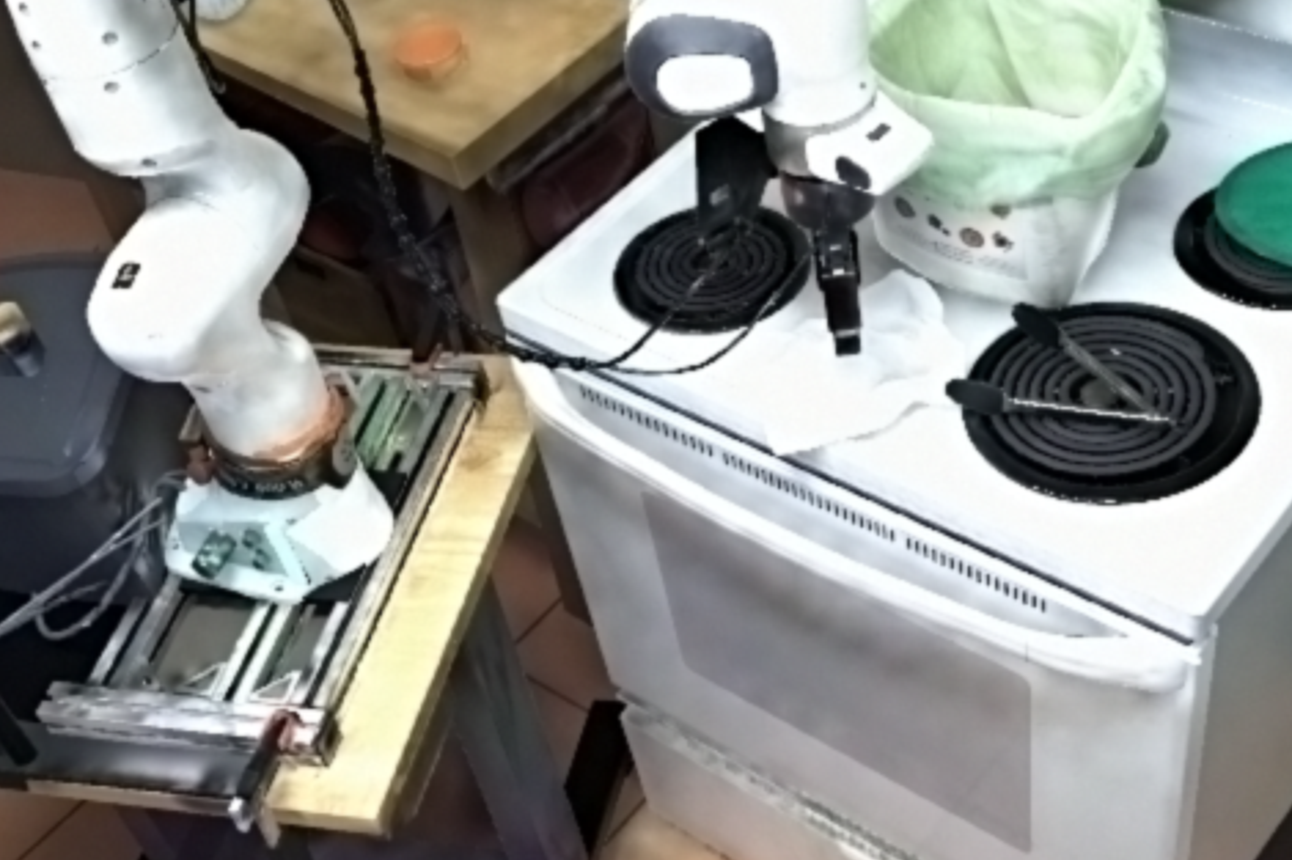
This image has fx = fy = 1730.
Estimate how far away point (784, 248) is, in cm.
165.6
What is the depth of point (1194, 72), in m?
1.699
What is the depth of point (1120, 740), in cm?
149.7
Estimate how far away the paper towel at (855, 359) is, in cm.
150.7
